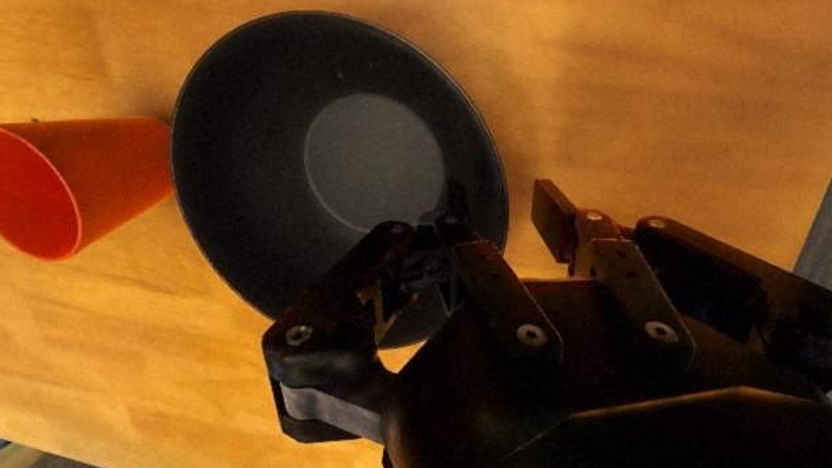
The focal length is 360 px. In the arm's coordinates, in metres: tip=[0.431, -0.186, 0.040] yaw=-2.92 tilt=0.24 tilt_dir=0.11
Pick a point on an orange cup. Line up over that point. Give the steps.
Orange cup: at (68, 173)
Going straight down, the gripper lands at: (497, 196)
Error right in the picture ≈ -0.210 m
Error up in the picture ≈ 0.011 m
Picture right, in the arm's axes = (cos(yaw), sin(yaw)) = (cos(-2.92), sin(-2.92)) = (-0.976, -0.220)
Picture up, in the arm's axes = (-sin(yaw), cos(yaw)) = (0.220, -0.976)
Move = error right × picture right + error up × picture up = -0.210 × (-0.976, -0.220) + 0.011 × (0.220, -0.976) = (0.207, 0.035) m
Goal = tip + move = (0.431, -0.186) + (0.207, 0.035) = (0.638, -0.151) m
Distance to move = √(0.207² + 0.035²) = 0.210 m
Lined up before moving (within 0.02 m)? 0.210 ≥ 0.02, so no
